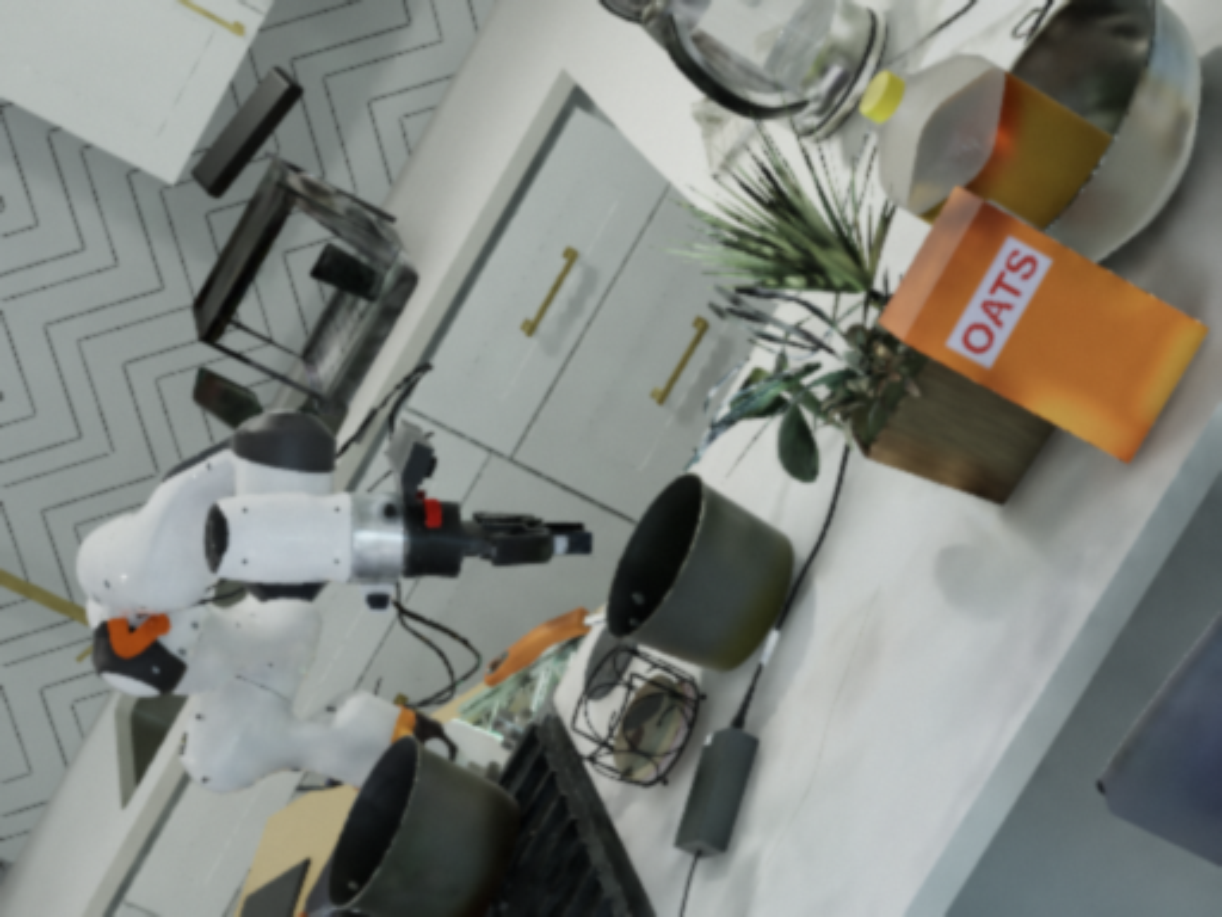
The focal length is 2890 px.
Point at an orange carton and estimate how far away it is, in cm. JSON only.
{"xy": [1008, 333], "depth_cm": 215.9}
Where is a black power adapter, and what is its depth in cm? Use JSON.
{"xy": [724, 798], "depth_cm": 255.0}
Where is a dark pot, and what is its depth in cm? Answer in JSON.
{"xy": [698, 545], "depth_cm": 262.8}
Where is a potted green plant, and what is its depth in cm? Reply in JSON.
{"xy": [922, 402], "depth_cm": 230.3}
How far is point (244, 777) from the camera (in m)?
3.39
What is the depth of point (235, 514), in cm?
268.2
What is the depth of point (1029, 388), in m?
2.17
